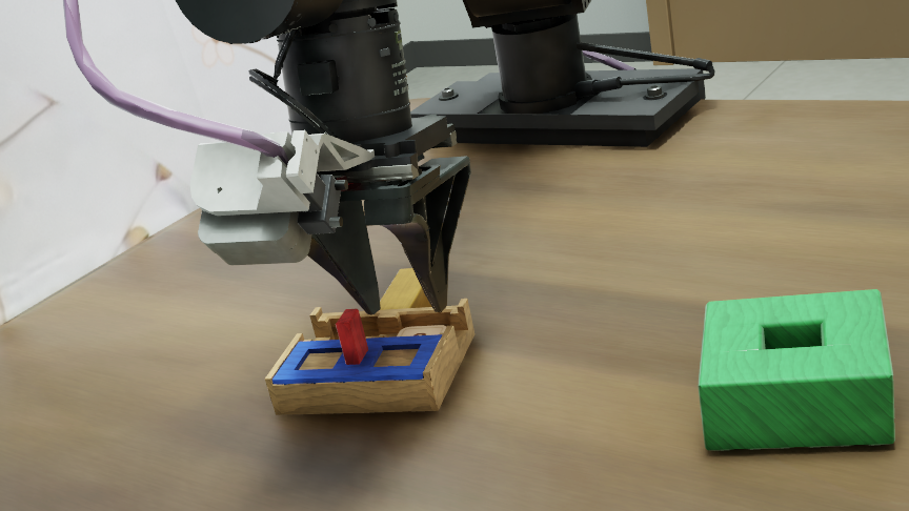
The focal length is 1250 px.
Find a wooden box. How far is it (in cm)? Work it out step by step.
Position in the image: (371, 363)
Edge pixels: (290, 343), (473, 338)
Apparent size = √((473 − 290)² + (343 − 338)²) = 183 px
Physical size ≈ 9.8 cm
Distance = focal length × physical size ÷ apparent size = 1250 × 9.8 ÷ 183 = 66.9 cm
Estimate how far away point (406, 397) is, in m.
0.62
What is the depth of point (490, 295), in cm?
72.2
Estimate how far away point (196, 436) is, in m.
0.66
